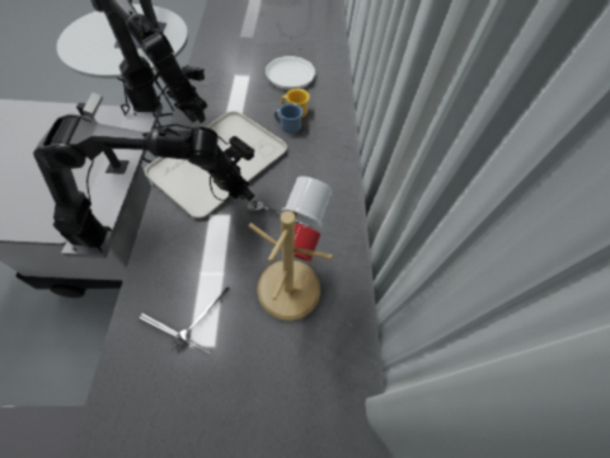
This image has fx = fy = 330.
Question: How distant is the white mug near (305, 199) from the white plate near (280, 73)? Reply in plain English.
Answer: Best guess: 87.3 centimetres.

Question: How distant is the yellow mug near (296, 96) from the wooden mug tree near (291, 284)? Reply in plain English.
Answer: Best guess: 67.4 centimetres.

Question: How distant is point (195, 447) from the blue mug near (291, 126)? Reply in plain English.
Answer: Best guess: 86.8 centimetres.

Question: How distant is point (117, 214) from point (318, 325)? Reply in plain English.
Answer: Best guess: 70.0 centimetres.

Question: How distant is point (341, 431) from point (310, 120)? Reply in plain English.
Answer: Best guess: 89.2 centimetres.

Question: How distant is point (181, 285) from point (51, 414)? Reply in plain English.
Answer: Best guess: 34.2 centimetres.

